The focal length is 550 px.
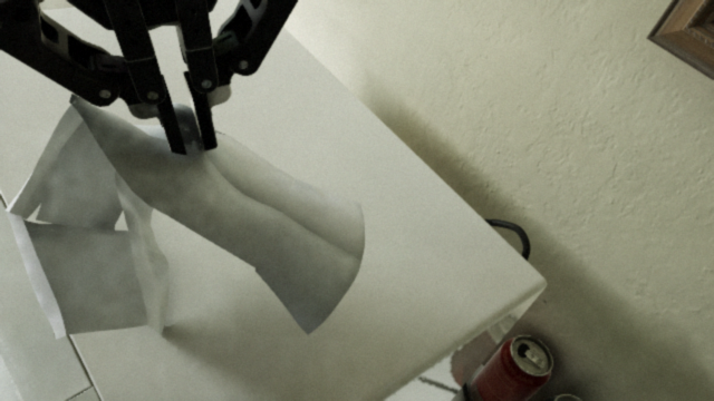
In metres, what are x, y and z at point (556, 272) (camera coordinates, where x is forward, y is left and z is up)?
(0.647, -0.234, -0.085)

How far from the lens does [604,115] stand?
0.542 m

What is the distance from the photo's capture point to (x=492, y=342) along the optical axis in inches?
20.64

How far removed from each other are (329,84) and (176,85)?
0.165 m

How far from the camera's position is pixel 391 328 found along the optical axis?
0.413 meters

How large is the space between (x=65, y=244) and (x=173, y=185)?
88mm

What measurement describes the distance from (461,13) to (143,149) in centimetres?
47.2

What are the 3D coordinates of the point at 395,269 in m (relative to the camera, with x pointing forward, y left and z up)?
(0.453, -0.032, -0.057)

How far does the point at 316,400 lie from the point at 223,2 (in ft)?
1.692

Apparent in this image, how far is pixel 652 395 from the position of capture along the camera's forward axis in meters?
0.603

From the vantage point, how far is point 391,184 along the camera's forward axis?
1.721 ft

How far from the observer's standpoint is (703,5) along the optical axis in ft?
1.413

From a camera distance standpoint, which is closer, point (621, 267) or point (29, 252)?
point (29, 252)

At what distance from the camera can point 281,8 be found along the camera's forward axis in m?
0.238

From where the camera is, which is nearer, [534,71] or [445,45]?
[534,71]

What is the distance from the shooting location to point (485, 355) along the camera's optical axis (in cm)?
56.4

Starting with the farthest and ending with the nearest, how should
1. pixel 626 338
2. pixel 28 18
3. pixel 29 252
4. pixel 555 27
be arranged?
1. pixel 626 338
2. pixel 555 27
3. pixel 29 252
4. pixel 28 18
